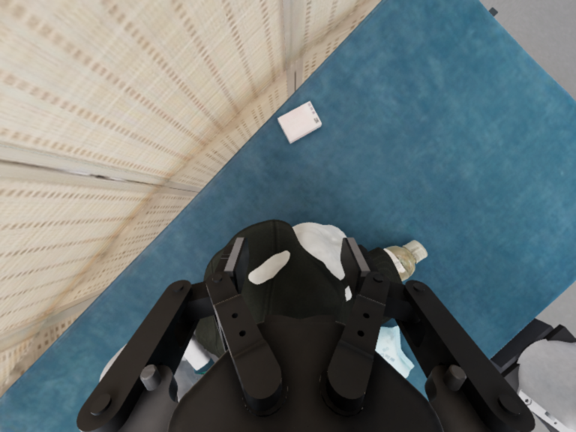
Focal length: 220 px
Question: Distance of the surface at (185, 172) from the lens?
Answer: 72.4 centimeters.

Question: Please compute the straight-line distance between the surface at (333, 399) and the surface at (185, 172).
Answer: 77.4 centimeters.

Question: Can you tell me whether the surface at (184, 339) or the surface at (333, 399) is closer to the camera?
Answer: The surface at (333, 399).

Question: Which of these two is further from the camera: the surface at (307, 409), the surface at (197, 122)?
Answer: The surface at (197, 122).

